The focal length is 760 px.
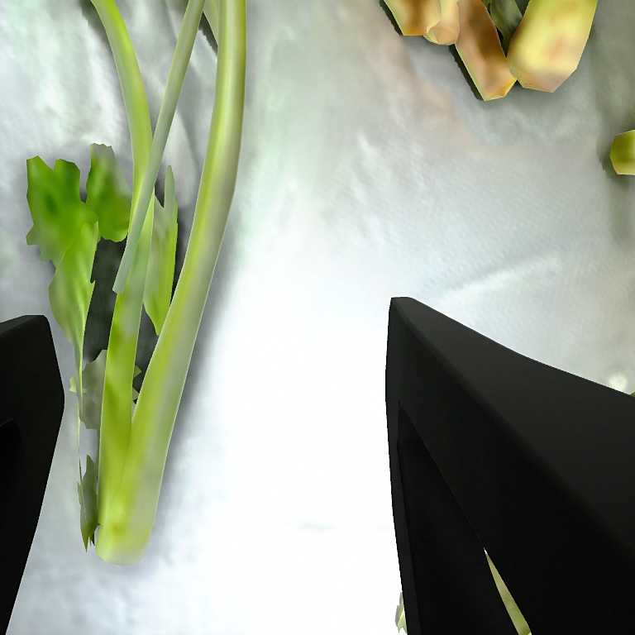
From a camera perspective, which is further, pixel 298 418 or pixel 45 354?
pixel 298 418

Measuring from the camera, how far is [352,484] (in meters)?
0.165

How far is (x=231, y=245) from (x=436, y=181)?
4.8cm

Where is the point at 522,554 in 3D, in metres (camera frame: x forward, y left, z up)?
(0.041, -0.011, -0.013)

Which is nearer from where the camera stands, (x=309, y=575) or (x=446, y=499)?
(x=446, y=499)

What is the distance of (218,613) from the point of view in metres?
0.158

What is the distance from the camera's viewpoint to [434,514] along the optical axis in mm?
80

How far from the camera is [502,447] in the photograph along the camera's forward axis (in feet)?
0.145

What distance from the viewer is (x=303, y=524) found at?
0.163 meters

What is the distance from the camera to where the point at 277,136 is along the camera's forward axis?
159mm

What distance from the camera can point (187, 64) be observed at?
0.133 meters

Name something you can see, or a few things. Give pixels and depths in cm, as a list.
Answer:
- small herb sprig (126,450): 14.4 cm

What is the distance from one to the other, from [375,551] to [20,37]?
127mm

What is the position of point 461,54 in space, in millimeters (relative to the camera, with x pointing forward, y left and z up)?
(165, -31, 57)

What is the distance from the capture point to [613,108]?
179 millimetres

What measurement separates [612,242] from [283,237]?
3.12 inches

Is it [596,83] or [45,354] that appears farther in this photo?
[596,83]

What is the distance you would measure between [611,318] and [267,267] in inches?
3.29
